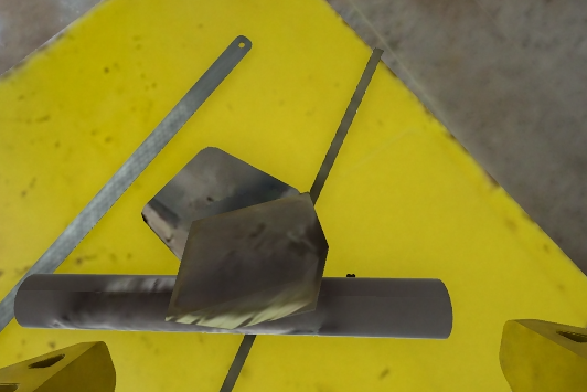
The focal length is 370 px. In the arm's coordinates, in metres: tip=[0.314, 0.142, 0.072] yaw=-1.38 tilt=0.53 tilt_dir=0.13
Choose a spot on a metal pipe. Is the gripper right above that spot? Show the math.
Metal pipe: at (92, 309)
Going straight down, the gripper lands at: (289, 302)
Gap right in the image ~ -0.102 m
Gap up in the image ~ -0.001 m
Image right, in the arm's axes = (cos(yaw), sin(yaw)) = (cos(-1.38), sin(-1.38)) = (0.190, -0.982)
Image up, in the arm's axes = (-sin(yaw), cos(yaw)) = (0.982, 0.190)
Move = gap right * image right + gap up * image up = -0.102 * (0.190, -0.982) + (-0.001) * (0.982, 0.190) = (-0.020, 0.100) m
Target = tip + move = (0.314, 0.142) + (-0.020, 0.100) = (0.294, 0.242) m
Distance to move = sqrt((-0.020)**2 + 0.100**2) = 0.102 m
Lined up (within 0.02 m)? 0.102 >= 0.02, so no
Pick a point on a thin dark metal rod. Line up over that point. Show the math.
Thin dark metal rod: at (338, 138)
Going straight down, the gripper lands at: (289, 302)
Gap right in the image ~ 0.038 m
Gap up in the image ~ 0.087 m
Image right, in the arm's axes = (cos(yaw), sin(yaw)) = (cos(-1.38), sin(-1.38)) = (0.190, -0.982)
Image up, in the arm's axes = (-sin(yaw), cos(yaw)) = (0.982, 0.190)
Move = gap right * image right + gap up * image up = 0.038 * (0.190, -0.982) + 0.087 * (0.982, 0.190) = (0.093, -0.021) m
Target = tip + move = (0.314, 0.142) + (0.093, -0.021) = (0.407, 0.121) m
Distance to move = sqrt(0.093**2 + (-0.021)**2) = 0.095 m
Already lined up (within 0.02 m)? 0.095 >= 0.02, so no
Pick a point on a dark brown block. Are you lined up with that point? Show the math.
Dark brown block: at (264, 241)
Going straight down, the gripper lands at: (289, 302)
Gap right in the image ~ -0.009 m
Gap up in the image ~ 0.027 m
Image right, in the arm's axes = (cos(yaw), sin(yaw)) = (cos(-1.38), sin(-1.38)) = (0.190, -0.982)
Image up, in the arm's axes = (-sin(yaw), cos(yaw)) = (0.982, 0.190)
Move = gap right * image right + gap up * image up = -0.009 * (0.190, -0.982) + 0.027 * (0.982, 0.190) = (0.025, 0.014) m
Target = tip + move = (0.314, 0.142) + (0.025, 0.014) = (0.339, 0.156) m
Distance to move = sqrt(0.025**2 + 0.014**2) = 0.029 m
Lined up (within 0.02 m)? 0.029 >= 0.02, so no
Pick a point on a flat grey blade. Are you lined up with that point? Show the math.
Flat grey blade: at (55, 251)
Going straight down, the gripper lands at: (289, 302)
Gap right in the image ~ -0.140 m
Gap up in the image ~ 0.032 m
Image right, in the arm's axes = (cos(yaw), sin(yaw)) = (cos(-1.38), sin(-1.38)) = (0.190, -0.982)
Image up, in the arm's axes = (-sin(yaw), cos(yaw)) = (0.982, 0.190)
Move = gap right * image right + gap up * image up = -0.140 * (0.190, -0.982) + 0.032 * (0.982, 0.190) = (0.005, 0.144) m
Target = tip + move = (0.314, 0.142) + (0.005, 0.144) = (0.319, 0.286) m
Distance to move = sqrt(0.005**2 + 0.144**2) = 0.144 m
Lined up (within 0.02 m)? 0.144 >= 0.02, so no
